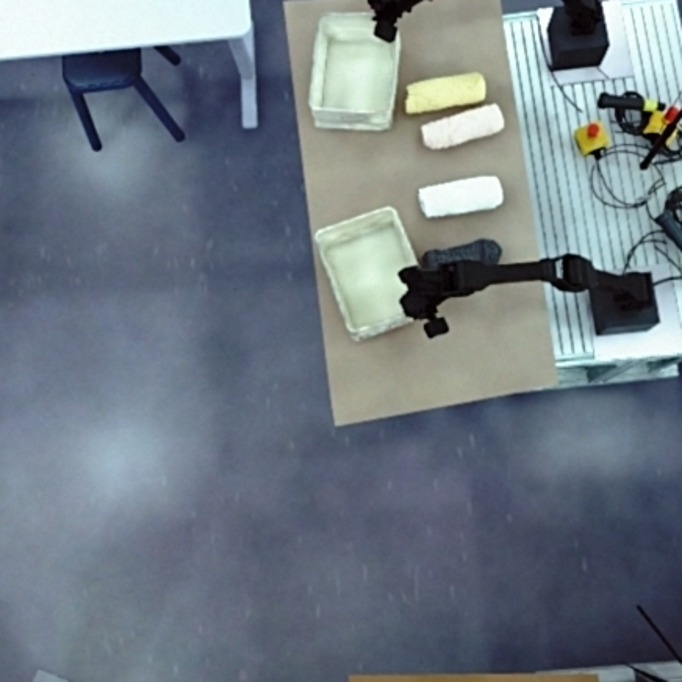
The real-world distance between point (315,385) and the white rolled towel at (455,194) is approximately 115 cm.
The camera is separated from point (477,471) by 316 cm.
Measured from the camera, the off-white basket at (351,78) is 247 cm away.
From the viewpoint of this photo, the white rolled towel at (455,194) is 232 cm away.
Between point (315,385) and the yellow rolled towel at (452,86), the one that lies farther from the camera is point (315,385).
